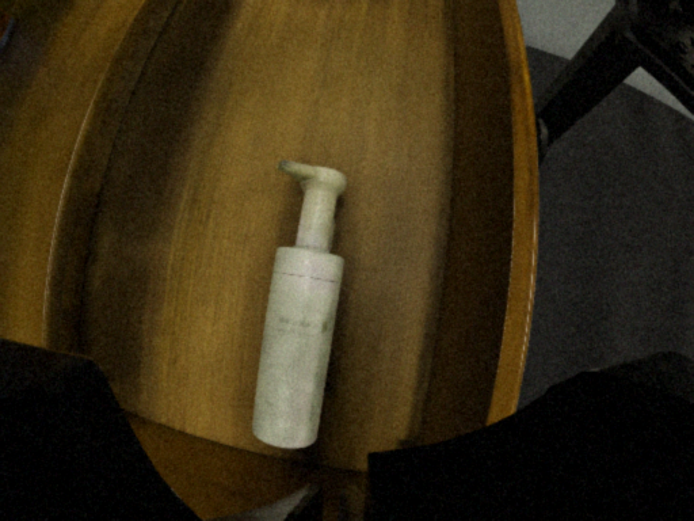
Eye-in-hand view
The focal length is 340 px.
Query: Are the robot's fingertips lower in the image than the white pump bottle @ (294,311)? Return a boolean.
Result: True.
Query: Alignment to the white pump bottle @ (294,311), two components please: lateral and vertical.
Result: Shift 0.025 metres to the left and 0.025 metres up.
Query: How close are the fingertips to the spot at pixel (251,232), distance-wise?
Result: About 0.191 metres.
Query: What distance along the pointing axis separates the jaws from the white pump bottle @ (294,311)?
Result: 0.105 metres or so.
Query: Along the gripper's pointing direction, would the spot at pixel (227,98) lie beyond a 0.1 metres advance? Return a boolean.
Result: True
